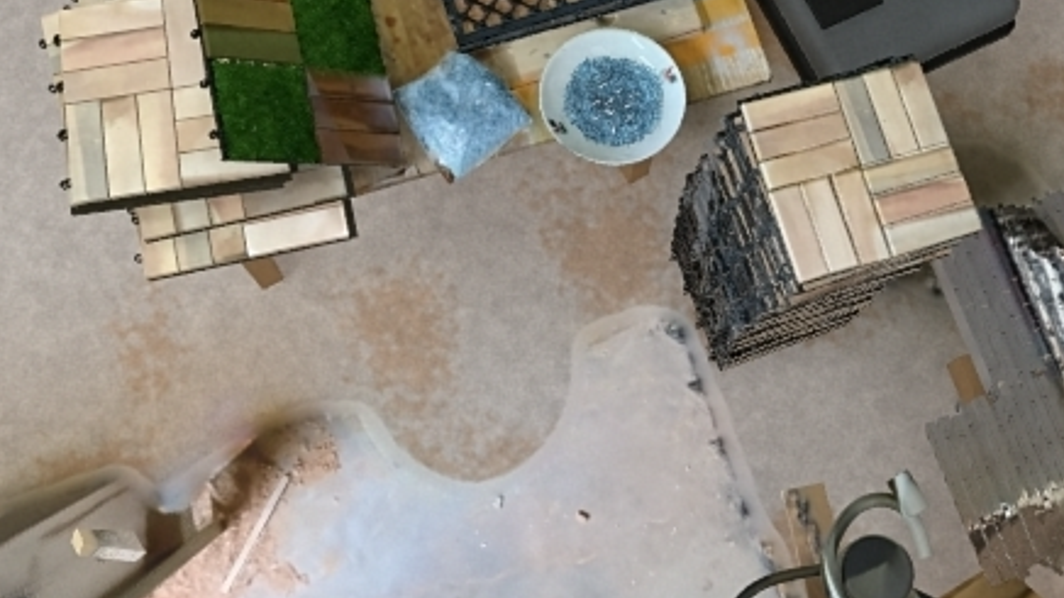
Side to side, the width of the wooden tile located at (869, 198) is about 1 foot.
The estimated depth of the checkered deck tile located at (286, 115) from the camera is 6 feet.
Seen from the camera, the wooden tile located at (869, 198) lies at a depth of 7 feet.
